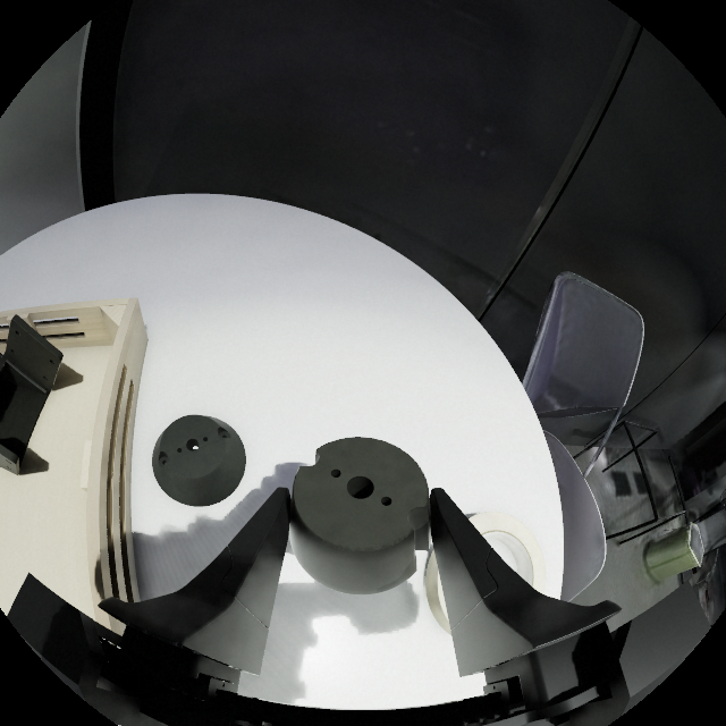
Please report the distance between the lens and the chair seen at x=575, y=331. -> Around 43.1 cm
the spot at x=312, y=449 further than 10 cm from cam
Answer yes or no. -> Yes
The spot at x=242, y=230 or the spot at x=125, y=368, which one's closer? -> The spot at x=125, y=368
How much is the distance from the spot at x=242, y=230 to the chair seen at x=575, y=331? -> Around 57.8 cm
